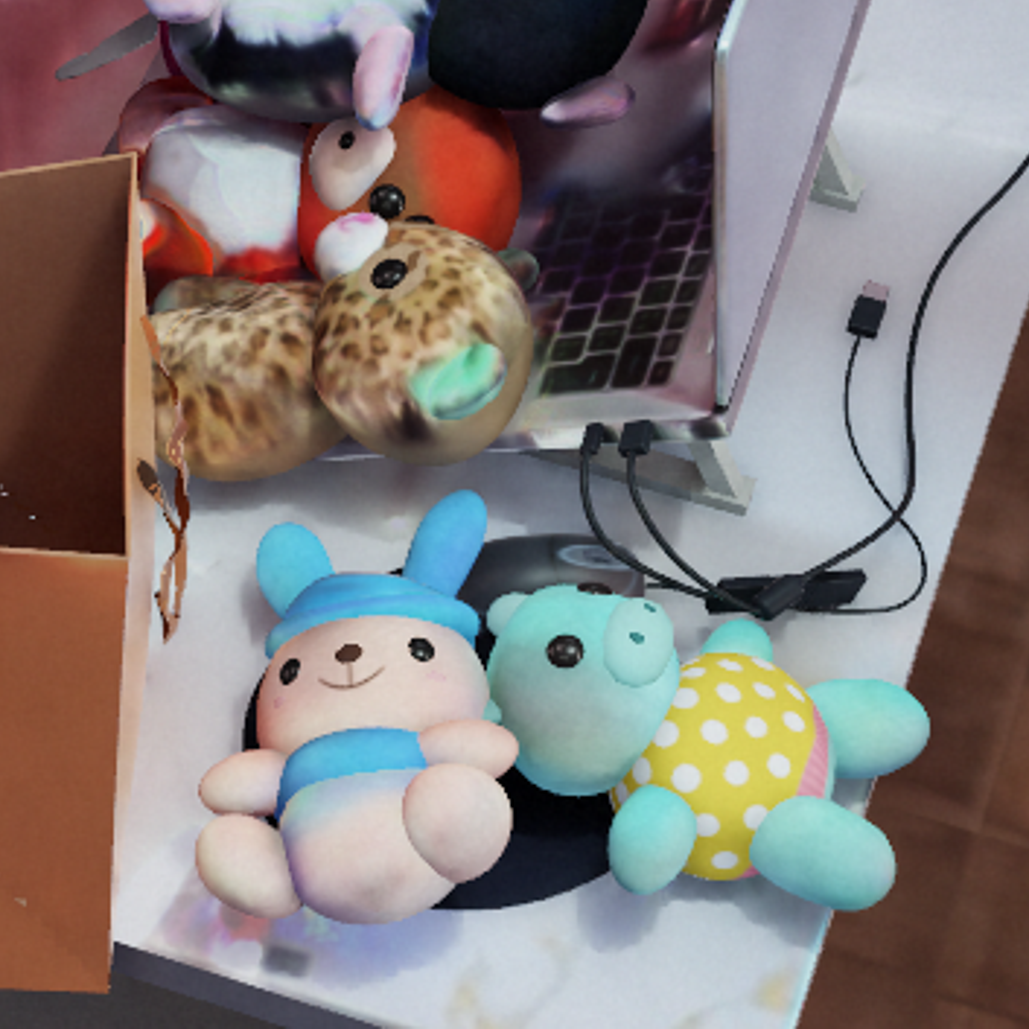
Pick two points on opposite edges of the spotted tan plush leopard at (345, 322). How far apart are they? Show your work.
True span ≈ 10.2 cm
Opposite edges: (338, 218), (354, 439)
Span in the image = √((354 − 338)² + (439 − 218)²) = 222 px
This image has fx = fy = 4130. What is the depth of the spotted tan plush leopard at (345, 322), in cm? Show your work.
Depth = focal length × true span / span in the image = 4130 × 10.2 / 222 = 189.8 cm
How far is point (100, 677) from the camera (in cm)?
161.4
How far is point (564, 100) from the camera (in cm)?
191.4
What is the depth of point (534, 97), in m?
1.918
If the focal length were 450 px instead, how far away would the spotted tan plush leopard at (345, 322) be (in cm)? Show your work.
Depth = focal length × true span / span in the image = 450 × 10.2 / 222 = 20.7 cm
